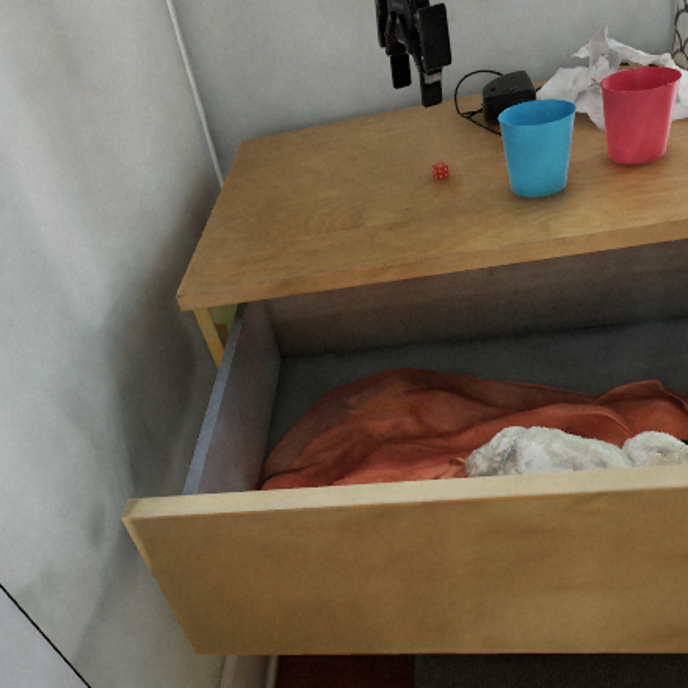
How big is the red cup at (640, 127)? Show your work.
Actual size ≈ 10.6 cm
Edges: (640, 67), (640, 162)
Size in the image = 162 − 67 = 95 px
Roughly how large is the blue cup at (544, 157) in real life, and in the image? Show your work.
Actual size ≈ 10.5 cm
Edges: (535, 100), (551, 194)
Size in the image = √((551 − 535)² + (194 − 100)²) = 95 px
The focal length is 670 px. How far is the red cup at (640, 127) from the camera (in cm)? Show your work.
Distance from the camera = focal length × actual size / size in the image = 670 × 10.6 / 95 = 74.8 cm
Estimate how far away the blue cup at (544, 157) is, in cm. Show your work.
Distance from the camera = focal length × actual size / size in the image = 670 × 10.5 / 95 = 74.1 cm
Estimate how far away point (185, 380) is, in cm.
95.7
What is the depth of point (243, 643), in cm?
62.1
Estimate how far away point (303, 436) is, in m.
0.814
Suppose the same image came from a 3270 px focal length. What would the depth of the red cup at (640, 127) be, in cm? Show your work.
Distance from the camera = focal length × actual size / size in the image = 3270 × 10.6 / 95 = 364.9 cm
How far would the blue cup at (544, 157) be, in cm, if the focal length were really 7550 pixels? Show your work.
Distance from the camera = focal length × actual size / size in the image = 7550 × 10.5 / 95 = 834.5 cm
